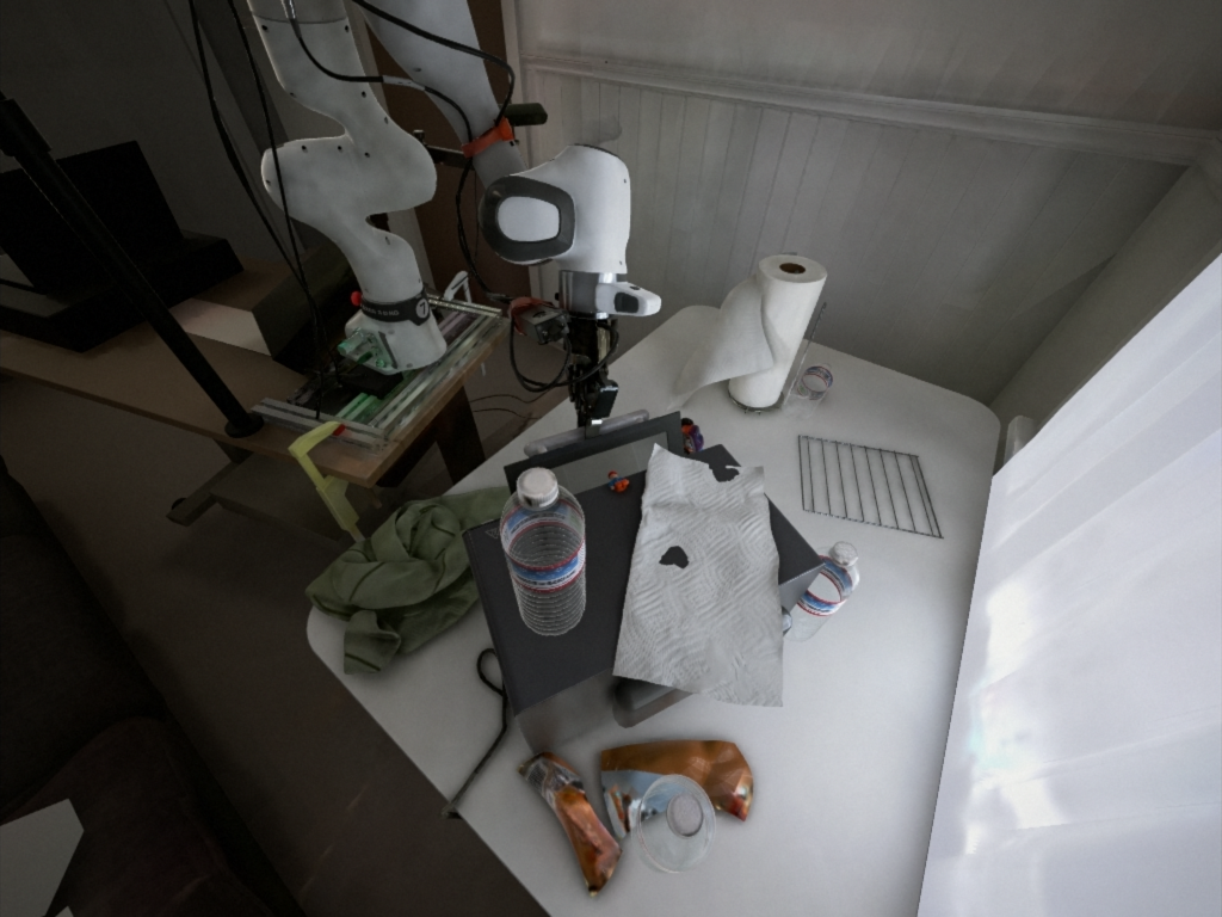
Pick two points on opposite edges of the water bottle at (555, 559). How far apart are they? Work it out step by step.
Actual span ≈ 6.0 cm
Edges: (506, 560), (584, 559)
Span in pixels = √((584 - 506)² + (560 - 559)²) = 78 px
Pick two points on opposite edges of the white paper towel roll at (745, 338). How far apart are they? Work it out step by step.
Actual span ≈ 17.6 cm
Edges: (714, 322), (792, 363)
Span in pixels = √((792 - 714)² + (363 - 322)²) = 88 px
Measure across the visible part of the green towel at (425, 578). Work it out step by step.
Actual span ≈ 18.5 cm
Edges: (382, 525), (458, 619)
Span in pixels = √((458 - 382)² + (619 - 525)²) = 121 px
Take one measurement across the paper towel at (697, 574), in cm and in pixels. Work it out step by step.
Actual span ≈ 15.1 cm
Edges: (631, 563), (777, 587)
Span in pixels = √((777 - 631)² + (587 - 563)²) = 148 px
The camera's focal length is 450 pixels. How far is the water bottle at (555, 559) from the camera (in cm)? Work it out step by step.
Distance from the camera = focal length · actual span / span in pixels = 450 · 6.0 / 78 = 34.6 cm
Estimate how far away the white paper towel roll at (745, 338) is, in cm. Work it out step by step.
Distance from the camera = focal length · actual span / span in pixels = 450 · 17.6 / 88 = 90.0 cm
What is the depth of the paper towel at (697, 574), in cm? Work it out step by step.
Distance from the camera = focal length · actual span / span in pixels = 450 · 15.1 / 148 = 45.9 cm
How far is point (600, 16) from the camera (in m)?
1.420
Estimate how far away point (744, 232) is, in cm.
154.6
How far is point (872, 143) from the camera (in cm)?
121.2
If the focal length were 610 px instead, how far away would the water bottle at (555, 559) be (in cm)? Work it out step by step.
Distance from the camera = focal length · actual span / span in pixels = 610 · 6.0 / 78 = 46.9 cm
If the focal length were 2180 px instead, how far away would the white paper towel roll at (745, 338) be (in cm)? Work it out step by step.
Distance from the camera = focal length · actual span / span in pixels = 2180 · 17.6 / 88 = 436.0 cm
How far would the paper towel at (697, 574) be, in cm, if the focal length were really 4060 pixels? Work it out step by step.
Distance from the camera = focal length · actual span / span in pixels = 4060 · 15.1 / 148 = 414.2 cm
